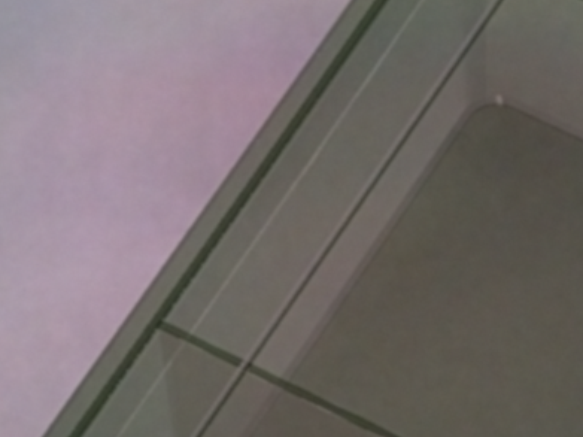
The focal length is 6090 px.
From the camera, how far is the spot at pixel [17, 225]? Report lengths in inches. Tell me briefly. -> Looks like 26.3 inches.
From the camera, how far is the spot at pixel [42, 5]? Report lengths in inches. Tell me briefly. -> Looks like 26.9 inches.
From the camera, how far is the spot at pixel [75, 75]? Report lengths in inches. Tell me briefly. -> Looks like 26.7 inches.
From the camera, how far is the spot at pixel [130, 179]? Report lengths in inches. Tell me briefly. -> Looks like 26.4 inches.
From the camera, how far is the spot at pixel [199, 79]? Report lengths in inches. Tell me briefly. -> Looks like 26.6 inches.
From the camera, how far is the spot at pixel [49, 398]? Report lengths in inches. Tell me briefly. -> Looks like 25.8 inches.
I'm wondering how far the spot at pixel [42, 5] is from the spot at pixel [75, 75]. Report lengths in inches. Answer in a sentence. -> The distance is about 0.4 inches.
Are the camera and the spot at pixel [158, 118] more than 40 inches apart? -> no
